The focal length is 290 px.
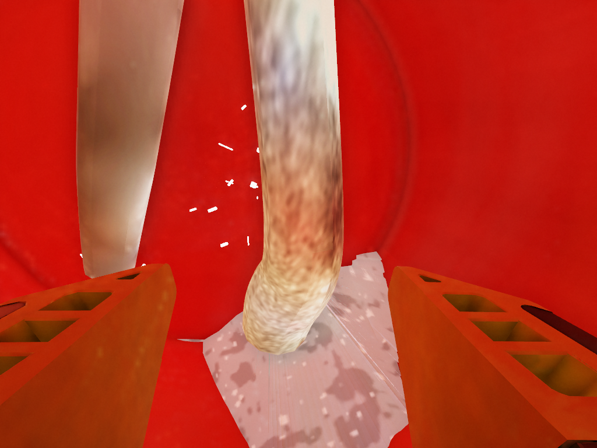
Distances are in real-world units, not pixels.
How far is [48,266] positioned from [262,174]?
12.5 cm

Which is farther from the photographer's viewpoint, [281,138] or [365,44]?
[365,44]

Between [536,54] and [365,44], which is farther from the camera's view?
[365,44]

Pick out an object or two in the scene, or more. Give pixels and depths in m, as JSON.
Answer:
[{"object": "mottled bent cylinder", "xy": [303, 68], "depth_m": 0.100}, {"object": "long brown-grey cylinder", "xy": [120, 160], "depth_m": 0.109}]

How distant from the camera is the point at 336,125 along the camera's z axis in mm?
116

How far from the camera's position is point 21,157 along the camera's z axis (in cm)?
12.7

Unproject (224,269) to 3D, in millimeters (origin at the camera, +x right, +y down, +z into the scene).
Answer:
(-44, 27, 170)

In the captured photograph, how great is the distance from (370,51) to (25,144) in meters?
0.16

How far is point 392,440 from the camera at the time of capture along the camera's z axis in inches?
5.08

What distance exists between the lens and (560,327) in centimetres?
5.8

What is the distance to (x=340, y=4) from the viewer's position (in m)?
0.12

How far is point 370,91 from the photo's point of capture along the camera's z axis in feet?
0.47

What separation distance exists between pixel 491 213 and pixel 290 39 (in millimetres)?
105

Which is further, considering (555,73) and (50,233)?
(50,233)

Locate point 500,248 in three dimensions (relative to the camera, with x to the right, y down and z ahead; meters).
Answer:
(0.084, 0.010, 0.118)

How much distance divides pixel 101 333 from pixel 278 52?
97 millimetres

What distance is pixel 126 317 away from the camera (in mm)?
67

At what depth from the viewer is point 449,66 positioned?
11.4 cm
